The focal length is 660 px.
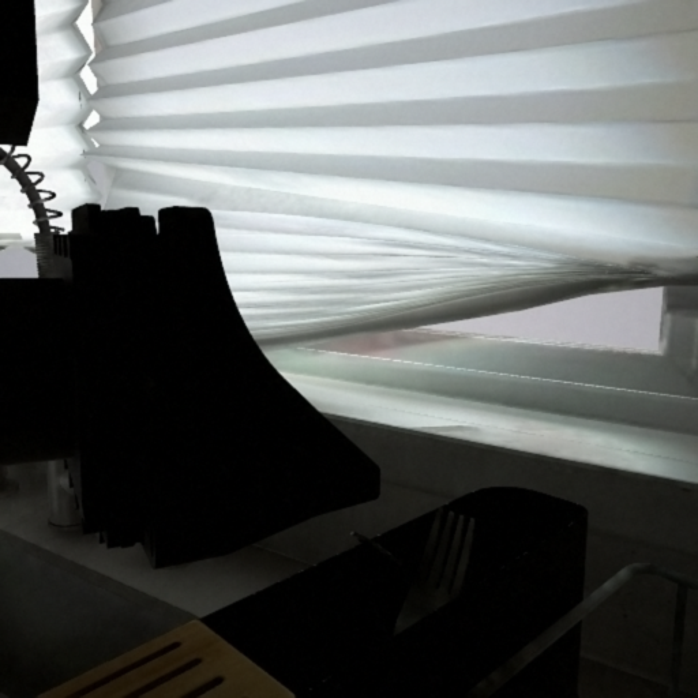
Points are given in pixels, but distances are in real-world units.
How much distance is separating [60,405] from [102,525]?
0.117 feet

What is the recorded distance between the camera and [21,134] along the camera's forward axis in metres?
0.205

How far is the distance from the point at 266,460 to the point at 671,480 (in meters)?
0.340

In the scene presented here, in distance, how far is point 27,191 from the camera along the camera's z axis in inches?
26.53

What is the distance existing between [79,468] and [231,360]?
0.170 feet

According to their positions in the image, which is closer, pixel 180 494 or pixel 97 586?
pixel 180 494

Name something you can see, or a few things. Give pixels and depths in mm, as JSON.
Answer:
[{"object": "fork", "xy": [423, 601], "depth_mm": 282}]

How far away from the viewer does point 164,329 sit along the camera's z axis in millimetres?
186

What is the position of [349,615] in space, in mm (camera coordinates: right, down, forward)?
(0, 122, 299)

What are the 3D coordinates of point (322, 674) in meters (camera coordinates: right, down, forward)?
(-0.012, 0.145, 0.292)

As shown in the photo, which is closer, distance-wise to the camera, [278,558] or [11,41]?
[11,41]

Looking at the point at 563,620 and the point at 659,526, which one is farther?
the point at 659,526

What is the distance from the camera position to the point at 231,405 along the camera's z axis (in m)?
0.202

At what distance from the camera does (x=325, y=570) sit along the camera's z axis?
0.936 feet

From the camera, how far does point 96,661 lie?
675 mm

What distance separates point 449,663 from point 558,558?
8.2cm

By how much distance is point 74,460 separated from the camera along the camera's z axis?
0.196 m

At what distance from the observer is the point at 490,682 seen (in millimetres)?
242
